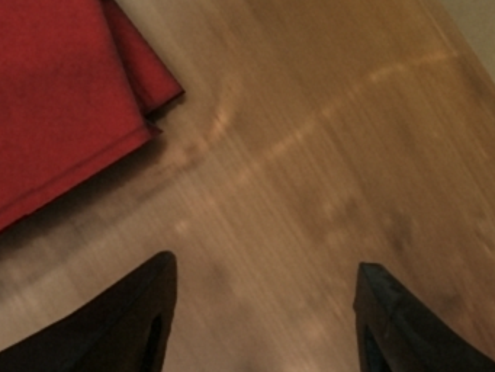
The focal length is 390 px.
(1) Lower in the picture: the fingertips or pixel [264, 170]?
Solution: The fingertips
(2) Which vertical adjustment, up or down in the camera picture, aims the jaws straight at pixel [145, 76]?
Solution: Up
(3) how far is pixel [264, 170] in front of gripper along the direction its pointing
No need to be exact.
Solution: 4 inches
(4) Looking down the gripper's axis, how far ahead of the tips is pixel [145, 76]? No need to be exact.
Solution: 4 inches
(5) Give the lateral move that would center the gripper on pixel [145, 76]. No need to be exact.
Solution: Left by 2 inches
